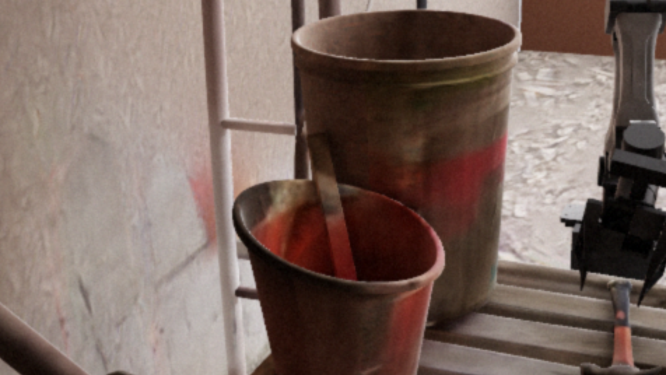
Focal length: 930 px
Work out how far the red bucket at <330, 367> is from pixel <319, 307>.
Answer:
It's about 0.09 meters.
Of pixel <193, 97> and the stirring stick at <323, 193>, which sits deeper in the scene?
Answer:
Pixel <193, 97>.
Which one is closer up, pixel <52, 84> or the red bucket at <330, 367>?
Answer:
The closer one is the red bucket at <330, 367>.
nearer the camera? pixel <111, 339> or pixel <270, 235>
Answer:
Looks like pixel <270, 235>.
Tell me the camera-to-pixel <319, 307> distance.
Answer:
I'd estimate 1.02 meters.
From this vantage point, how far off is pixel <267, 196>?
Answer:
Somewhere near 1.19 meters.
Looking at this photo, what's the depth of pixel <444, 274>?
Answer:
About 1.30 meters.
